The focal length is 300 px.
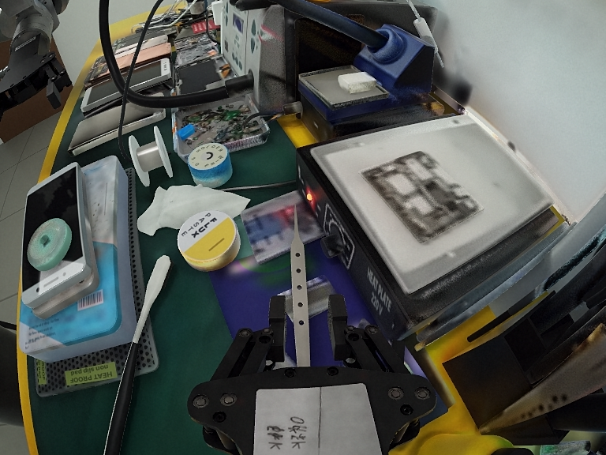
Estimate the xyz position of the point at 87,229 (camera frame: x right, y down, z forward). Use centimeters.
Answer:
(-17.0, 0.2, 19.3)

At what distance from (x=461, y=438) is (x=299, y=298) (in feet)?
0.448

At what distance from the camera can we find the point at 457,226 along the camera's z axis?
183 millimetres

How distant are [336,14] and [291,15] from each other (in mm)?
50

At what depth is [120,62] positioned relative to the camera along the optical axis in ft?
1.356

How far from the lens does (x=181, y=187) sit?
0.262m

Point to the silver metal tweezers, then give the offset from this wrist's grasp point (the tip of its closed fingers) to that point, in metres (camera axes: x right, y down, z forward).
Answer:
(296, 265), offset (-0.007, -0.017, 0.055)

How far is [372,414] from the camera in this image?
0.282ft

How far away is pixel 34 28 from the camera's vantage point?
190 mm

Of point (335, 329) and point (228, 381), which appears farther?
point (335, 329)

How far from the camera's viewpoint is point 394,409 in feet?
0.285

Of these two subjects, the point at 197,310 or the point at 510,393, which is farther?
the point at 197,310

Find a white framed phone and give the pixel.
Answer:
[153,76]

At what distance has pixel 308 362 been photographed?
0.176m

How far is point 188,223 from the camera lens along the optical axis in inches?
8.97

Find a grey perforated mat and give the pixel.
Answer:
(95, 374)

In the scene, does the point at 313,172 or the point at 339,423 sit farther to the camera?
the point at 313,172

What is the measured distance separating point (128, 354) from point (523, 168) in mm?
367

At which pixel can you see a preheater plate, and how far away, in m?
(521, 212), 0.192 m

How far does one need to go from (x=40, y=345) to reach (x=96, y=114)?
35.8 cm

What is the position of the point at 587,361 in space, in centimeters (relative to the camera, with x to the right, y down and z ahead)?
(11.1, 5.2, 7.0)
